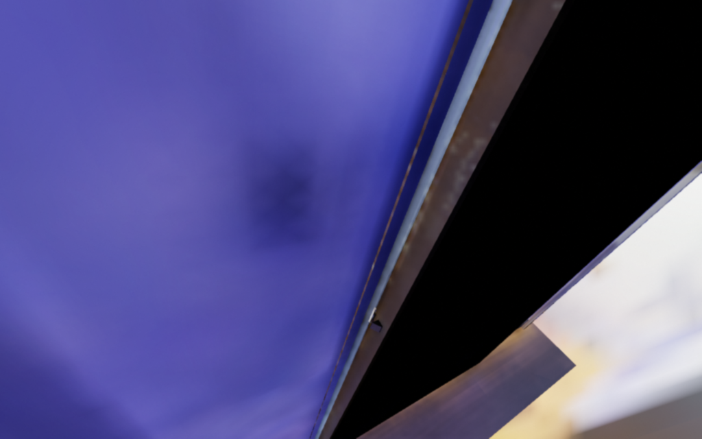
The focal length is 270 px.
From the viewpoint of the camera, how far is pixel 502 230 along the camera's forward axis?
1.199 feet

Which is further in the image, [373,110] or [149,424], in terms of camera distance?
[149,424]

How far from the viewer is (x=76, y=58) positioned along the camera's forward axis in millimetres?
125

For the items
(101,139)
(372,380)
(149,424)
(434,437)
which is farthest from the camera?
(434,437)

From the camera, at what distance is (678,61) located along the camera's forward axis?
28.9 cm

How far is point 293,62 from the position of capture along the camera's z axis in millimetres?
166

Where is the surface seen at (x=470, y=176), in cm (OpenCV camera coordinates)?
(12.0, -4.3, 26.6)

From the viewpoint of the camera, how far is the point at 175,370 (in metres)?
0.314

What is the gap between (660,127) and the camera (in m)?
0.397

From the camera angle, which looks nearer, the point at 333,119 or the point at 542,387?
the point at 333,119

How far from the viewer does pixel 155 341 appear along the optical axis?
0.879 ft

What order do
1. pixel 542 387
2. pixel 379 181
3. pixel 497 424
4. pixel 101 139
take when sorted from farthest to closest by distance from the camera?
1. pixel 542 387
2. pixel 497 424
3. pixel 379 181
4. pixel 101 139

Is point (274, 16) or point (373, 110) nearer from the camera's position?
point (274, 16)

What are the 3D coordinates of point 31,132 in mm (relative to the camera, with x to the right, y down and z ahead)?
(-160, -43, 133)

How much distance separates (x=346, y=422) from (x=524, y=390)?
1.125 m

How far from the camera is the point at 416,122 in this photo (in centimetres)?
24.2

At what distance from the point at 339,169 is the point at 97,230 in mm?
177

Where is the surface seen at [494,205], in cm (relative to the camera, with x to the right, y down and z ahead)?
(16.6, -1.6, 30.6)

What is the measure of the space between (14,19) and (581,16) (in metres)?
0.313

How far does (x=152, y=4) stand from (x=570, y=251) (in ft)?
2.831

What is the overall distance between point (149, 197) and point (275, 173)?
8.5 centimetres

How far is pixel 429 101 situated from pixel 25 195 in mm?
280

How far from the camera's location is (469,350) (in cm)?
96.8
